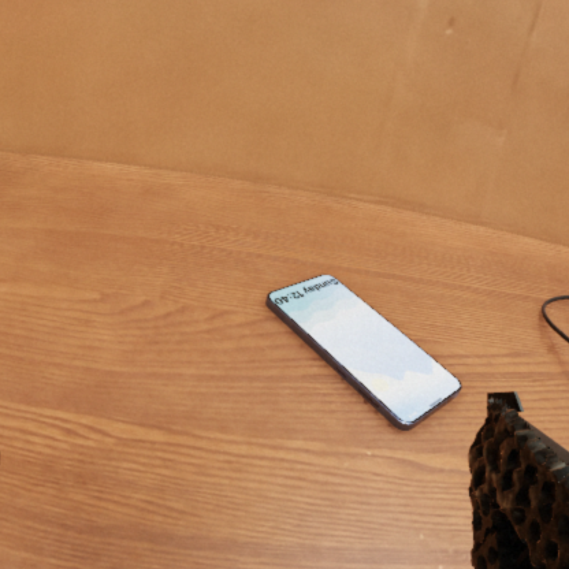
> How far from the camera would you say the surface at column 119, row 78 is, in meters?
Roughly 0.544 meters
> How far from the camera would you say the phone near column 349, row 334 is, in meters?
Roughly 0.407 meters
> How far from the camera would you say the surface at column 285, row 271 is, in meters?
Roughly 0.474 meters
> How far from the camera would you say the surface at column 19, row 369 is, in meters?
Roughly 0.319 meters
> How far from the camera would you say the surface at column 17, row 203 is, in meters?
Roughly 0.480 meters
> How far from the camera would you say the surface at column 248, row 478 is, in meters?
Roughly 0.295 meters
